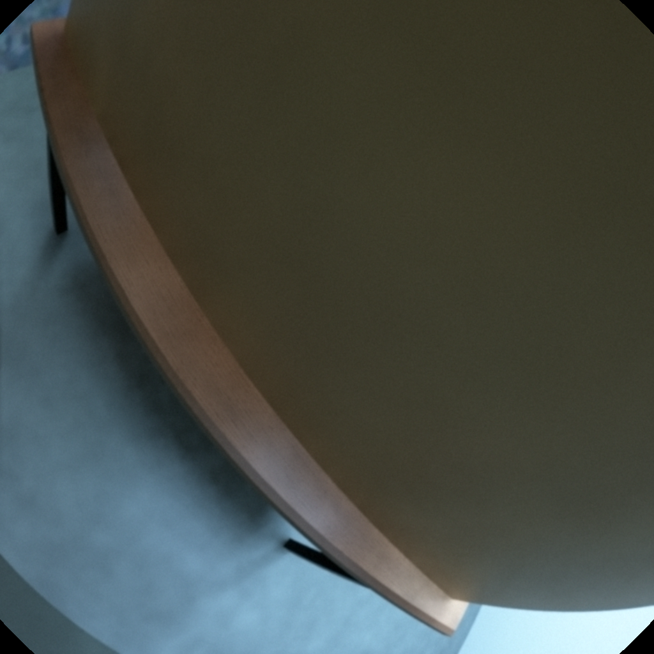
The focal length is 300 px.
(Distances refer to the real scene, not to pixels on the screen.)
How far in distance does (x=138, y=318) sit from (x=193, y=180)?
156mm

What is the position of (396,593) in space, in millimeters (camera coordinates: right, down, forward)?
(124, 470, 378)

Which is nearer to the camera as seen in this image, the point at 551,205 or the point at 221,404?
the point at 551,205

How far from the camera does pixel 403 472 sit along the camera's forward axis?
272mm

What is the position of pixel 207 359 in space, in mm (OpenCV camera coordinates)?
(-135, 36, 321)

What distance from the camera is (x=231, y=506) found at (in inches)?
36.33

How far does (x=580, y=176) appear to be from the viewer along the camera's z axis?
88 millimetres

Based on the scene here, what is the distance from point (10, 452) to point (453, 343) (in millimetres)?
1145

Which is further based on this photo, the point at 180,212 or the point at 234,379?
the point at 234,379

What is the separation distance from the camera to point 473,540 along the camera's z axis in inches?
10.81

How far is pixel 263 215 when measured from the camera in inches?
8.07

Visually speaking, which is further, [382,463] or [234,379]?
[234,379]

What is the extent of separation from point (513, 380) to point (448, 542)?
299 mm

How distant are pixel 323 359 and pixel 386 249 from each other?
0.379ft

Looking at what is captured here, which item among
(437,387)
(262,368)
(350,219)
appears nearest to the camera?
(350,219)

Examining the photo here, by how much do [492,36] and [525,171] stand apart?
0.219ft

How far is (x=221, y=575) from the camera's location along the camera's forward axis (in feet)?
2.592

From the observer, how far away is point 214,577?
2.536 ft

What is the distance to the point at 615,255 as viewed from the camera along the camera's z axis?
0.092 metres

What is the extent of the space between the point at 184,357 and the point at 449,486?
30.3 cm

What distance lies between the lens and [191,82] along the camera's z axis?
0.558 feet

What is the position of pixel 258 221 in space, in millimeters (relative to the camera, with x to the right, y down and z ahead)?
(-51, -78, 211)

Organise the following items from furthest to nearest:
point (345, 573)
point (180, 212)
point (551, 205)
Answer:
1. point (345, 573)
2. point (180, 212)
3. point (551, 205)
